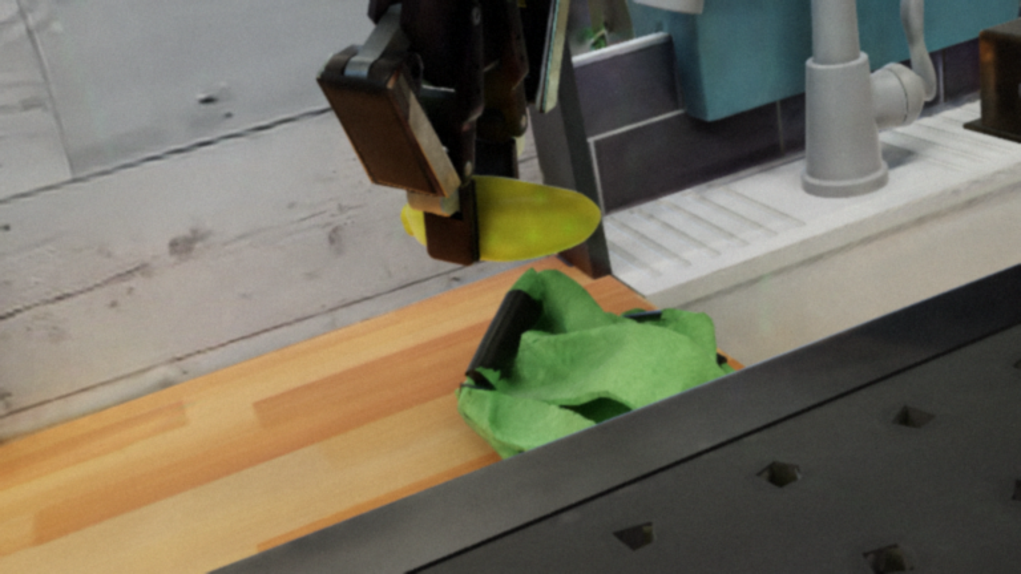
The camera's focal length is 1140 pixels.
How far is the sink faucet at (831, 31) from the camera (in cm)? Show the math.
Actual size ≈ 2.4 cm
Opposite edges: (812, 32), (857, 31)
Size in pixels = √((857 − 812)² + (32 − 31)²) = 45 px
Distance = focal length × actual size ÷ size in pixels = 1140 × 2.4 ÷ 45 = 60.8 cm
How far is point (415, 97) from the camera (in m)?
0.38
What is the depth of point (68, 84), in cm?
53.4
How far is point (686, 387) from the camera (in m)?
0.42
